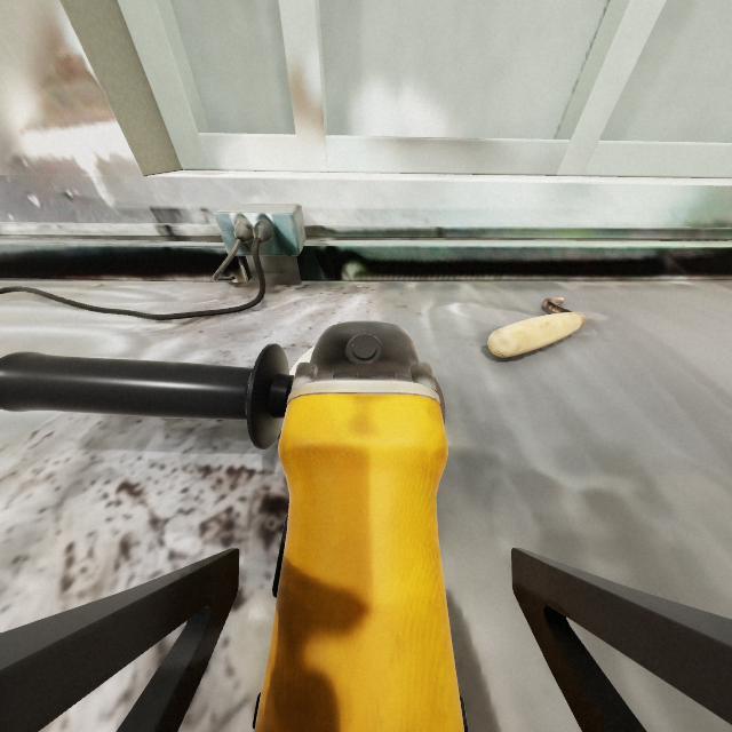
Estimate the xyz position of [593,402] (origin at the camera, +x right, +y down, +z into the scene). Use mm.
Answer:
(200, 32, 216)

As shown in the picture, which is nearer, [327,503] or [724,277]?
[327,503]

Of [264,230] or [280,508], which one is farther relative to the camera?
[264,230]

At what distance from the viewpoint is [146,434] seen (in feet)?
0.611

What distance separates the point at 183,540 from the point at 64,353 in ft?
0.866

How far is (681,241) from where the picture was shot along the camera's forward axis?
0.387 metres

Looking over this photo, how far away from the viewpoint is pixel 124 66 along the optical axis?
0.298 metres

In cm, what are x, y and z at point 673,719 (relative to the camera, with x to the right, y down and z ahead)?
(12.1, 13.9, 9.6)

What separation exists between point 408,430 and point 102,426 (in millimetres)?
245

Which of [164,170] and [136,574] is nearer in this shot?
[136,574]

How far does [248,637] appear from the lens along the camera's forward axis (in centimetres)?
11.1

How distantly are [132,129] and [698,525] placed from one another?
651 millimetres

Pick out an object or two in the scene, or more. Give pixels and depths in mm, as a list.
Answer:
- electrical outlet box [276,220]: 305 mm
- black power cord [119,311]: 305 mm
- yellow angle grinder [374,581]: 65 mm

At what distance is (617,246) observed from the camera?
14.59 inches

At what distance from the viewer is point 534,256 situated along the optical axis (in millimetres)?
376

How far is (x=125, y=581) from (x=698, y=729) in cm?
25.5

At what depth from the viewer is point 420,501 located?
8.2 cm

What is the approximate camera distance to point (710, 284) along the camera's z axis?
40.6cm
